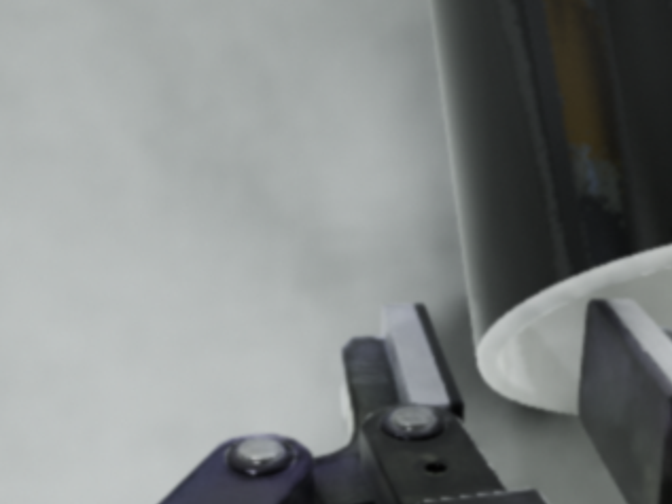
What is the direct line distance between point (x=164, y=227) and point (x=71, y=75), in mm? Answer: 38mm.
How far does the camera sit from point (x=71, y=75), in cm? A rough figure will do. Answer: 21cm.
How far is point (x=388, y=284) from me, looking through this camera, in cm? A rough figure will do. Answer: 21cm.
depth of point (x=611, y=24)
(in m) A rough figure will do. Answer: 0.16m.
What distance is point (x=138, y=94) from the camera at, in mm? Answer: 211mm.
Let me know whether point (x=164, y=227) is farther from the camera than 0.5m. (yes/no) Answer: No.
